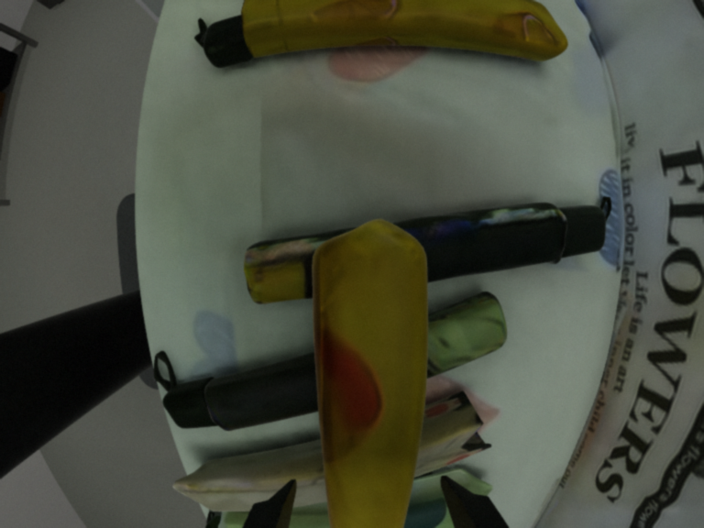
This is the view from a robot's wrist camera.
[INFO] jaw tip to the black umbrella near (284, 393) distance: 7.5 cm
[INFO] shift to point the fingers at the spot at pixel (233, 107): 9.6 cm to the left, 23.5 cm up
[INFO] the spot at pixel (233, 509) in-plane fingertip correction: 10.4 cm to the left, 7.5 cm down
[INFO] sideways move to the spot at pixel (221, 437): 12.3 cm to the left
